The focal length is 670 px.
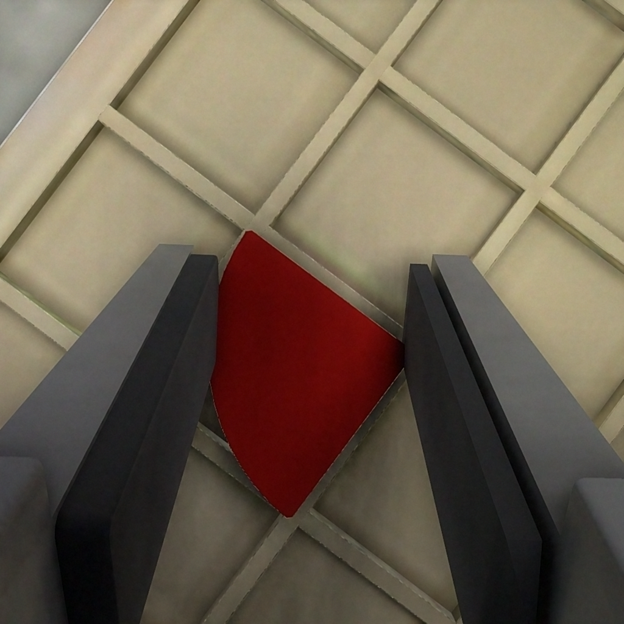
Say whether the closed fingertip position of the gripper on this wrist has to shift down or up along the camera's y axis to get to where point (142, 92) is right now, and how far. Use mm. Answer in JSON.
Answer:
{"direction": "up", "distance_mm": 32}

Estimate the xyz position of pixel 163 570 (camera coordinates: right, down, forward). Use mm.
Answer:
(-22, 38, 99)

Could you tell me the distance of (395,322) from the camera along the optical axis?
0.317 ft

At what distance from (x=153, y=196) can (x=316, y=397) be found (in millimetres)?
42

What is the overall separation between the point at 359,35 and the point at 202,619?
0.294 ft

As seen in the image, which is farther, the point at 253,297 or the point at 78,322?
the point at 78,322

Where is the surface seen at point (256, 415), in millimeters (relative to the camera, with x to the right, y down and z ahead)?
(-6, 12, 79)

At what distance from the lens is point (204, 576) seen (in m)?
0.099

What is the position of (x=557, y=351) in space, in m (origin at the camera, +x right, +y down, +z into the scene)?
(0.037, 0.006, 0.100)

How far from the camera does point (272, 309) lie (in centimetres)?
7.9

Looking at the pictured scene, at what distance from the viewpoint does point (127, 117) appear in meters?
0.100

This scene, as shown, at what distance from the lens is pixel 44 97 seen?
97 millimetres

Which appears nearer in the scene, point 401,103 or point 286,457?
point 286,457

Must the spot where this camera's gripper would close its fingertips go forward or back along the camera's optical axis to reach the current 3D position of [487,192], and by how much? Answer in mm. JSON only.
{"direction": "forward", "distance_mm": 20}

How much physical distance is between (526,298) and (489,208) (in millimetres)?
15

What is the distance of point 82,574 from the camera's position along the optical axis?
39mm

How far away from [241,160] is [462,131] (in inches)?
1.28

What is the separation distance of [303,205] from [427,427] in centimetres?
4.7

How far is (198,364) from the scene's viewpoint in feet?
0.219

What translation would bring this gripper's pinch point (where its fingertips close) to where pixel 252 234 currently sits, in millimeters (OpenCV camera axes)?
(-7, -8, -1)

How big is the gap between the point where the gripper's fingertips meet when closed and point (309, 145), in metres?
0.028

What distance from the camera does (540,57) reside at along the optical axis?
0.330ft

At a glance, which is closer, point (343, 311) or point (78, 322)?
point (343, 311)

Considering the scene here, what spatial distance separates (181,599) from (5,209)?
6.2 centimetres

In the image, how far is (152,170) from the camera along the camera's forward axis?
0.100 m
